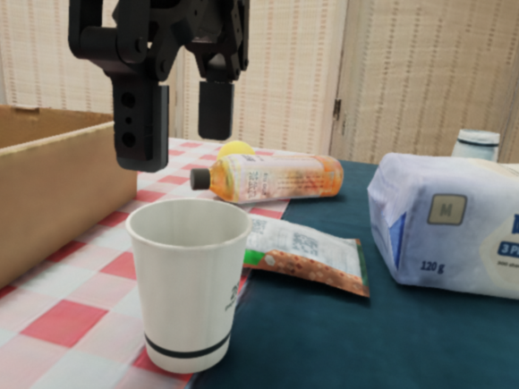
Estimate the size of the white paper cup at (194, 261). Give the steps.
Physical size ~ 10.4 cm
Endpoints: (184, 198), (213, 365)
Apparent size = sqrt((213 - 184)**2 + (365 - 198)**2) = 169 px
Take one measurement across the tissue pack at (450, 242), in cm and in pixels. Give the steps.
Physical size ~ 12.0 cm
Endpoints: (447, 289), (456, 157)
Apparent size = sqrt((456 - 447)**2 + (289 - 157)**2) = 132 px
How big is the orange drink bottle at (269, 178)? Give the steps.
Physical size ~ 18.7 cm
Endpoints: (210, 178), (343, 178)
Apparent size = 343 - 210 = 133 px
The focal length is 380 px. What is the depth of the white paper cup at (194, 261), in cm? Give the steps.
Depth = focal length * physical size / apparent size = 380 * 10.4 / 169 = 23.4 cm
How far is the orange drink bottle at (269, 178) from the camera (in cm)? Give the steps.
Depth = focal length * physical size / apparent size = 380 * 18.7 / 133 = 53.4 cm
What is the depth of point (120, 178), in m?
0.448
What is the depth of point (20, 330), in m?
0.245
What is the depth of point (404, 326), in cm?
27.3
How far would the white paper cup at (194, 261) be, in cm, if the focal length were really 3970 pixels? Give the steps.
Depth = focal length * physical size / apparent size = 3970 * 10.4 / 169 = 244.3 cm
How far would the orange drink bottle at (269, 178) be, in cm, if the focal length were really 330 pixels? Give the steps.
Depth = focal length * physical size / apparent size = 330 * 18.7 / 133 = 46.4 cm
